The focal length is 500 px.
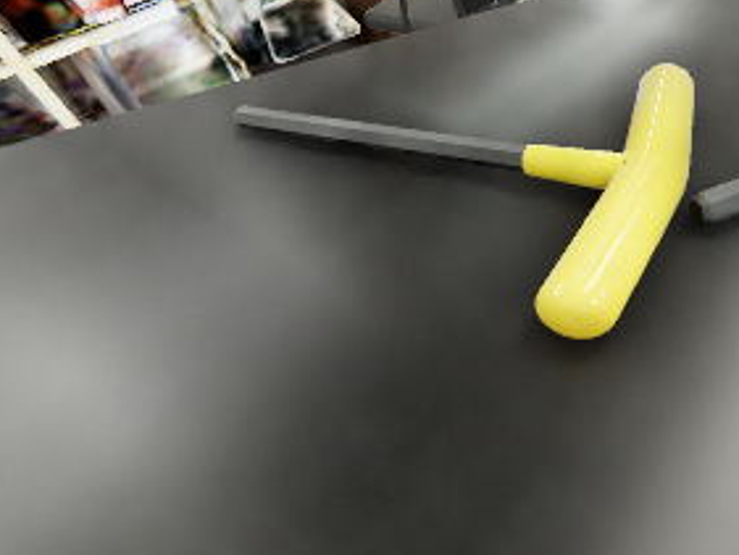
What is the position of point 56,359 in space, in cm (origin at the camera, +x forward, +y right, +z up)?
(17.7, -7.7, -2.2)

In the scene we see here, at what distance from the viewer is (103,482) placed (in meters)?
0.143

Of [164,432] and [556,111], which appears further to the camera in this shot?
[556,111]

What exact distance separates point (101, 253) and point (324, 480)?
125 mm

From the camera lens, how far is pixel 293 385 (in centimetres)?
14.3

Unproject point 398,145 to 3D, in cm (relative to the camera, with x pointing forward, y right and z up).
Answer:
(19.4, 1.6, 5.0)

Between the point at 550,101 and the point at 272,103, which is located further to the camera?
the point at 272,103

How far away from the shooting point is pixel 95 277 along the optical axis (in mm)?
200

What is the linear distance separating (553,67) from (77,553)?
0.232m

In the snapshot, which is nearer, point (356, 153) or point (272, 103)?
point (356, 153)

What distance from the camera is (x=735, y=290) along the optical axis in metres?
0.114

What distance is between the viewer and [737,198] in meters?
0.124

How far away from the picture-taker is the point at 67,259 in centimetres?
21.2

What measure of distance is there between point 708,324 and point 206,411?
0.430 feet

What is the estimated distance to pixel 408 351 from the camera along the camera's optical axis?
138mm

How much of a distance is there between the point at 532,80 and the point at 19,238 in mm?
203

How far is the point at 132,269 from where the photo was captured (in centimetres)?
19.8
